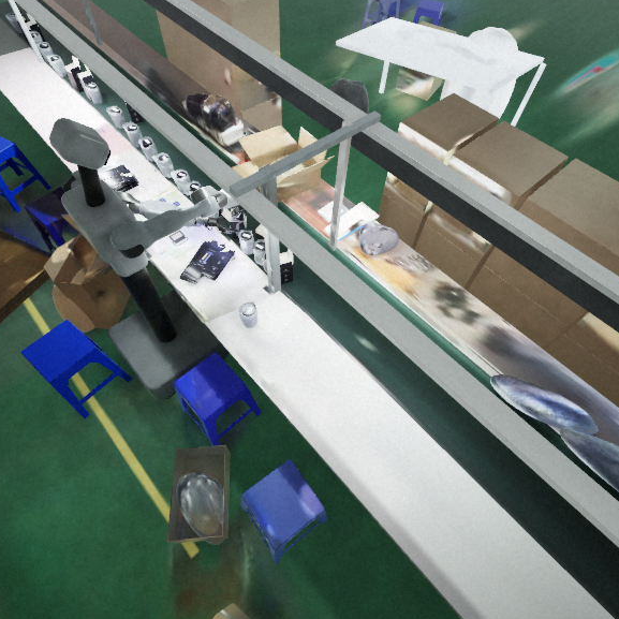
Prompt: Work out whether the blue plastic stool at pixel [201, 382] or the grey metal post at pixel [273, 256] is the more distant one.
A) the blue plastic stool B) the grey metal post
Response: A)

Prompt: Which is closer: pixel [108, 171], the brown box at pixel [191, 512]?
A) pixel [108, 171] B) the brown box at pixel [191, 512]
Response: B)

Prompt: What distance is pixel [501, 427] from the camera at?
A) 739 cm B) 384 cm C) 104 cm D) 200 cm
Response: C)

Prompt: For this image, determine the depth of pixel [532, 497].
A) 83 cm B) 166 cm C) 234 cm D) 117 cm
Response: B)

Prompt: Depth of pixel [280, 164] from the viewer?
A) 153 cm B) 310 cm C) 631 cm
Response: A)

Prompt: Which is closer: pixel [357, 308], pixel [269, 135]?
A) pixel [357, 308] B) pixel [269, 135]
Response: A)

